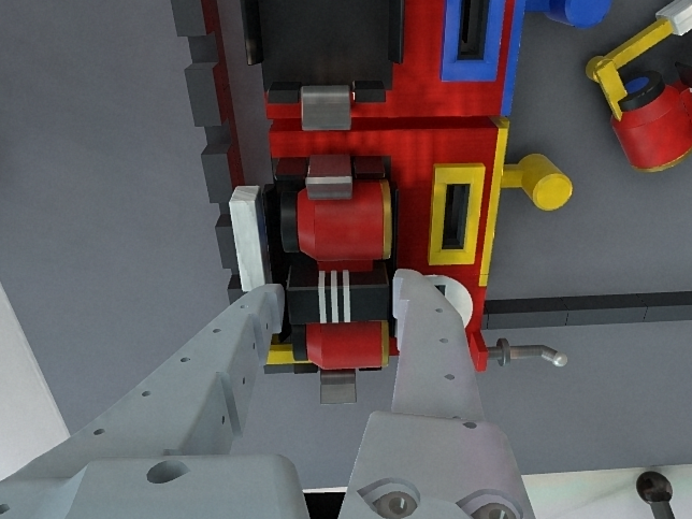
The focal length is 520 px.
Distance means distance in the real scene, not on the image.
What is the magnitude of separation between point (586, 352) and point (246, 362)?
0.173 metres

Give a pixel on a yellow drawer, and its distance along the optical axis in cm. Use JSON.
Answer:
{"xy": [543, 176], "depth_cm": 15.1}

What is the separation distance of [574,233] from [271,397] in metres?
0.145

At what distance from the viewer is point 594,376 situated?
229 mm

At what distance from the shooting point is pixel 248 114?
0.551 feet

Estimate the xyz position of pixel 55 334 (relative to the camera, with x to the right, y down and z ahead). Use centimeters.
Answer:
(-11.5, 3.0, 21.1)

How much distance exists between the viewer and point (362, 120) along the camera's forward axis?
135mm

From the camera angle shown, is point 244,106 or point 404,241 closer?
point 404,241

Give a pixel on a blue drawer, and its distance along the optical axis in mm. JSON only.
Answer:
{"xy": [579, 9], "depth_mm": 127}

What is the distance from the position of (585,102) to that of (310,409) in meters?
0.168

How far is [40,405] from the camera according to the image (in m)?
0.233

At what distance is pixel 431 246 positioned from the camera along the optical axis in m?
0.141

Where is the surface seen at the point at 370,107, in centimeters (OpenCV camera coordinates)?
(0.6, -3.7, 12.5)

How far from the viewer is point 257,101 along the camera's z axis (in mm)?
166

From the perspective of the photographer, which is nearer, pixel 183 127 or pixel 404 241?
pixel 404 241

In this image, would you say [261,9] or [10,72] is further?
[10,72]

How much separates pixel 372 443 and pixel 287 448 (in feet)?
0.666

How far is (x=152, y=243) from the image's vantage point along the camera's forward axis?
19.1 cm

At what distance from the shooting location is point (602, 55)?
6.27 inches
